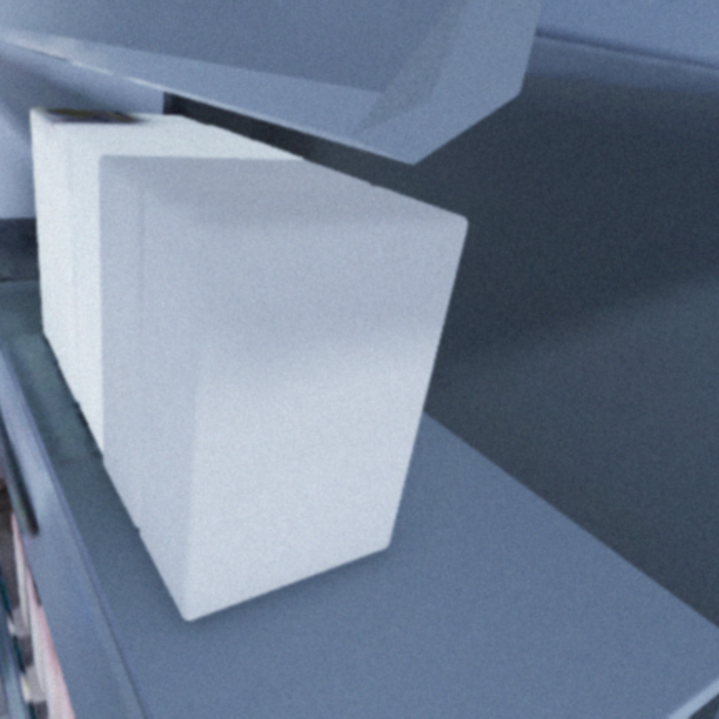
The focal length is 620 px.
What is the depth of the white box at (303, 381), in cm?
31.6
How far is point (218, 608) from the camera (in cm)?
30.9
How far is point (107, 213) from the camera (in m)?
0.318
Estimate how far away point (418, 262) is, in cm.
27.4
